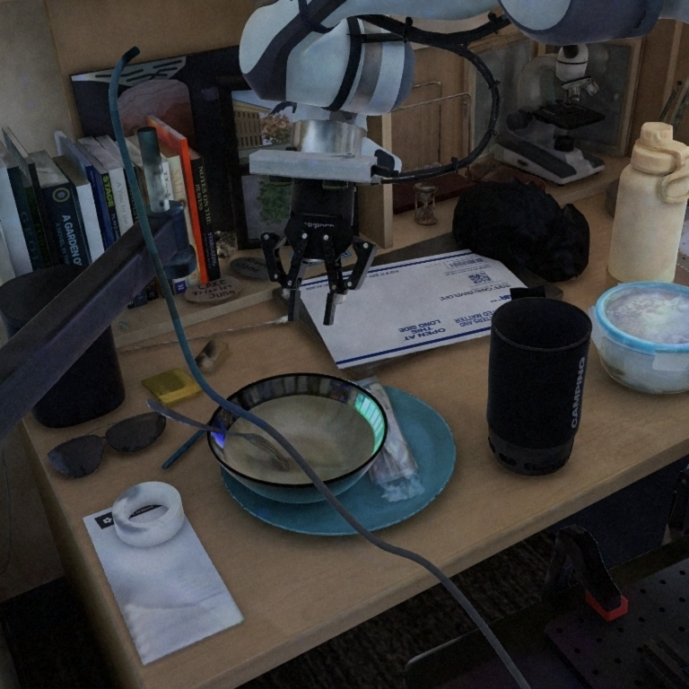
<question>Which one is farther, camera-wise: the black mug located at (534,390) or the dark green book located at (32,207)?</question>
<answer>dark green book</answer>
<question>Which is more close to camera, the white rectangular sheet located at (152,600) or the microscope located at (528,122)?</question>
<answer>white rectangular sheet</answer>
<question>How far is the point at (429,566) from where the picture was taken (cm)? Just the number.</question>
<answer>47.8</answer>
